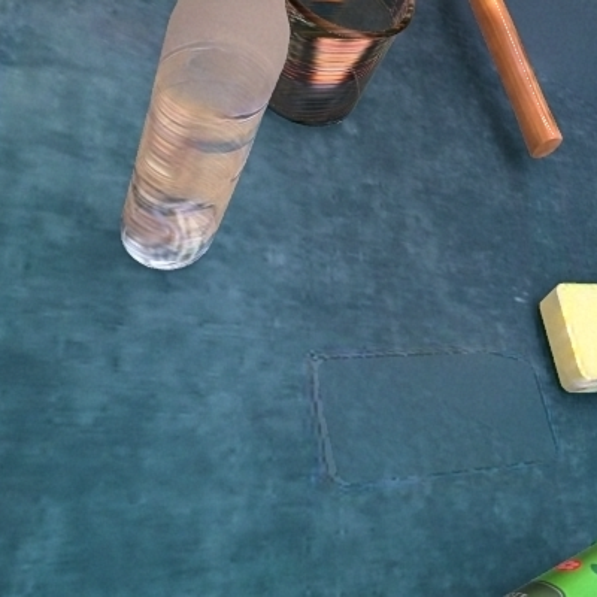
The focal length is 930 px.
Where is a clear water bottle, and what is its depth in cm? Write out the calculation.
Position in the image: (202, 94)
Opposite edges: (146, 116), (253, 142)
Apparent size = √((253 - 146)² + (142 - 116)²) = 110 px
True size ≈ 5.3 cm
Distance from the camera = focal length · true size / apparent size = 930 · 5.3 / 110 = 44.8 cm
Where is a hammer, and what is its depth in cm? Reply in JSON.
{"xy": [532, 117], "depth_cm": 67.7}
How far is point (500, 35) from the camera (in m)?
0.697
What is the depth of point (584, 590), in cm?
48.5
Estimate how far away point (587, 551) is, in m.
0.520
